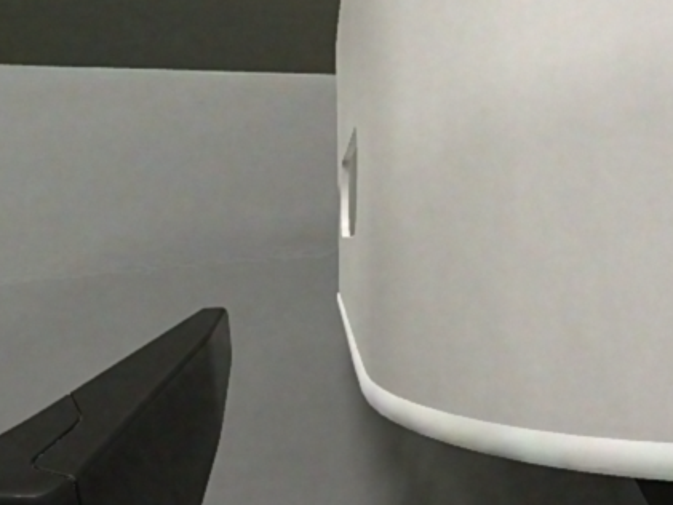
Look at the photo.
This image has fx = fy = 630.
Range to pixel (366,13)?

roughly 0.090 m

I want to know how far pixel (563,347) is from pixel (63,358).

roughly 0.210 m

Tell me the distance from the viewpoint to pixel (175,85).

roughly 0.445 m

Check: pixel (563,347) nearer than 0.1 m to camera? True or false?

true

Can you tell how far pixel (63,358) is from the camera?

roughly 0.230 m

